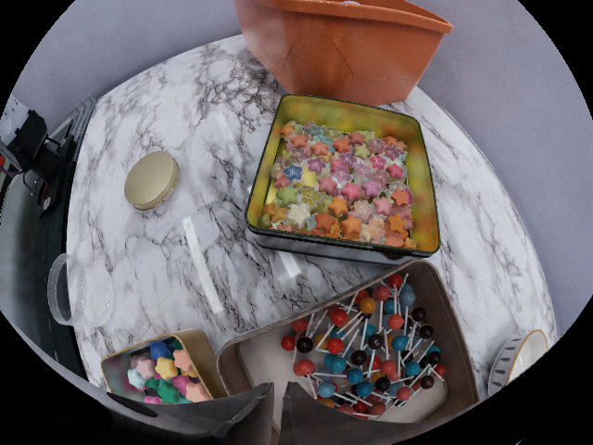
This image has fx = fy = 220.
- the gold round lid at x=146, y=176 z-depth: 9 inches
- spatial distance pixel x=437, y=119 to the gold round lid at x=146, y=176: 18 inches
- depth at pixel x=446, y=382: 6 inches
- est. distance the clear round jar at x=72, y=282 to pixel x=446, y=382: 19 inches
